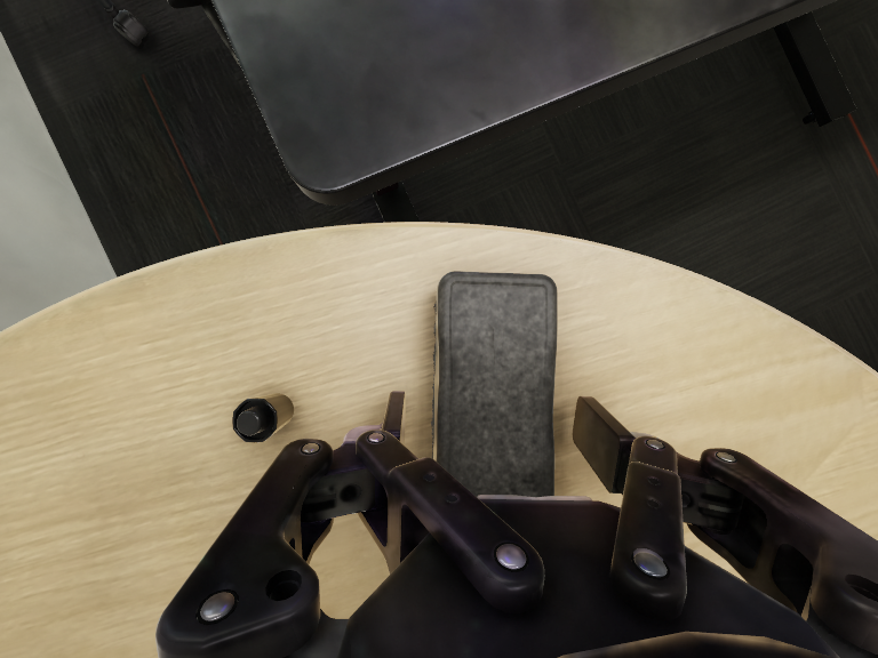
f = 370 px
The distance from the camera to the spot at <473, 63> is 16.9 cm.
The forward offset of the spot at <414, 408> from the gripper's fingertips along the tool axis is 0.5 cm.
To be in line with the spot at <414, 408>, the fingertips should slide 3.4 cm to the left.
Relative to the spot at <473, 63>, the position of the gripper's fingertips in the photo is lower.
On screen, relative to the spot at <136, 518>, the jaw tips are higher.
